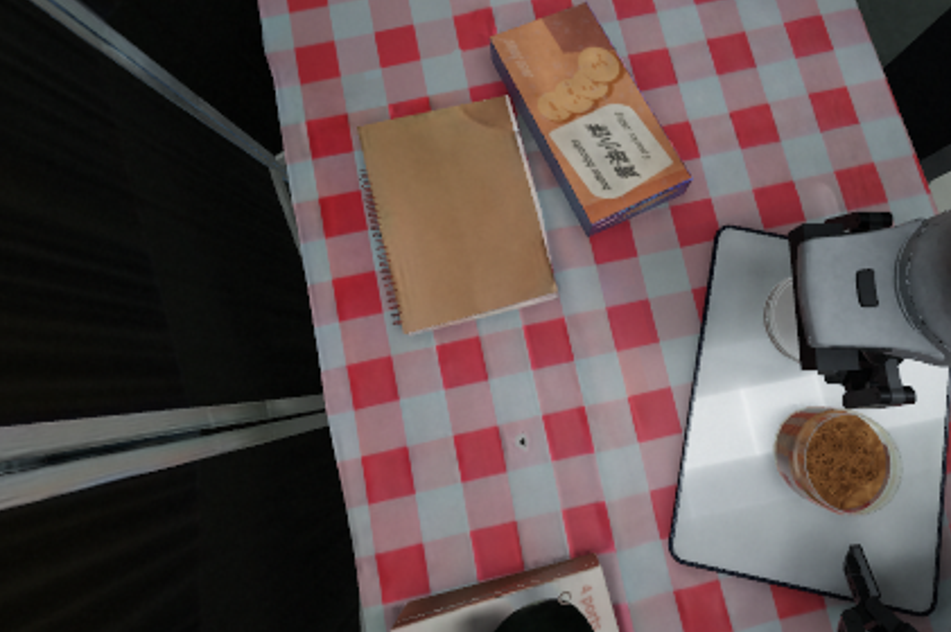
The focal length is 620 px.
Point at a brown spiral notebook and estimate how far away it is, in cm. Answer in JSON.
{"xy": [482, 229], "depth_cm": 58.5}
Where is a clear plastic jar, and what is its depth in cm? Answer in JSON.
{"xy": [816, 463], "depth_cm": 50.2}
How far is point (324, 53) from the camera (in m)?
0.638
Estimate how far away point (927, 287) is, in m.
0.322
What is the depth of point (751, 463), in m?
0.547
